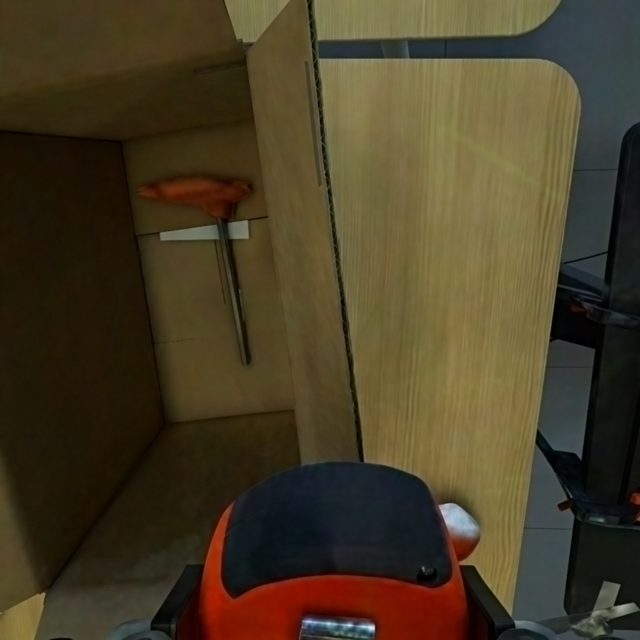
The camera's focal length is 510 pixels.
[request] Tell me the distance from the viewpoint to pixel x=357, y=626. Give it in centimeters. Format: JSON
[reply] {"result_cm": 13.5}
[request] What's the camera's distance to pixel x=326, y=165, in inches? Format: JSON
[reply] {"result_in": 7.8}
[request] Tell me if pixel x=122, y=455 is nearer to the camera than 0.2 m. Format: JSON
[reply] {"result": false}
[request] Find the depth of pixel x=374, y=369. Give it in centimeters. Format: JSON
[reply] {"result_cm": 59.4}
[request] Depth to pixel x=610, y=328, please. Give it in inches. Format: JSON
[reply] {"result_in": 21.2}
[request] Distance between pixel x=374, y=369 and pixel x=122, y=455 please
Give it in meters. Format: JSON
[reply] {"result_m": 0.283}
